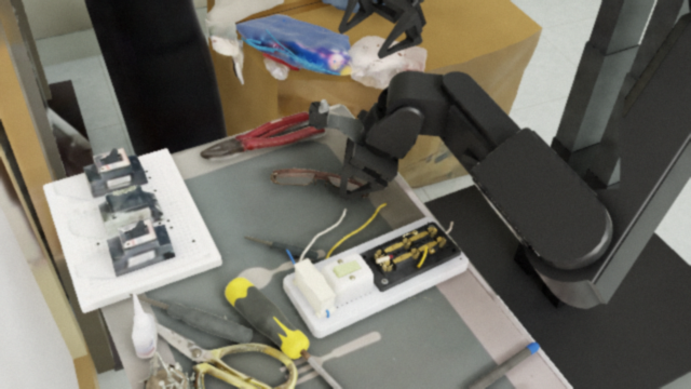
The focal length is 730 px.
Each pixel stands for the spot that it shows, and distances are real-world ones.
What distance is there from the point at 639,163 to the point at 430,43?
100.0cm

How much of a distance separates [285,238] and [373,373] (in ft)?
0.773

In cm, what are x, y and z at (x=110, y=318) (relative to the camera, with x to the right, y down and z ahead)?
(-28.8, 15.2, 89.1)

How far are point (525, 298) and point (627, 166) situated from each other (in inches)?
31.69

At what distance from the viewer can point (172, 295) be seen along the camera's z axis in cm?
91.9

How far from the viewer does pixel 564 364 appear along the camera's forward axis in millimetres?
1395

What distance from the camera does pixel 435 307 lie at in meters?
0.923

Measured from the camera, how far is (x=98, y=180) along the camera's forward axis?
3.252 ft

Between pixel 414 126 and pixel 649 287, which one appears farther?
pixel 649 287

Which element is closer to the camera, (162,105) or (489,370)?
(489,370)

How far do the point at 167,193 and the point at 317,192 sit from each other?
21.3 centimetres

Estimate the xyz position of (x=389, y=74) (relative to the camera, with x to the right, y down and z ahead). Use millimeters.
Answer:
(91, -249, 1505)

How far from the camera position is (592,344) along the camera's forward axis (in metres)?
1.431

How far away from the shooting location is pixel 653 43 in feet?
3.483

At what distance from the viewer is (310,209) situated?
3.394 feet

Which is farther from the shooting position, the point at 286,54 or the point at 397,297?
the point at 286,54

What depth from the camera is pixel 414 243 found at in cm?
94.7

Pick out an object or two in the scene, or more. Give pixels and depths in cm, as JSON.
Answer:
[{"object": "yellow scissors", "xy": [184, 344], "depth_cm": 86.1}, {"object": "yellow grey handled screwdriver", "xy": [261, 320], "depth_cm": 86.3}, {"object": "white breaker board", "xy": [139, 212], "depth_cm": 95.7}, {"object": "dark grey screwdriver", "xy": [298, 251], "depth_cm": 96.4}, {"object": "white power strip", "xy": [357, 271], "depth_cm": 89.9}, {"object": "blue bag", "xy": [301, 35], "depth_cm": 161.0}]
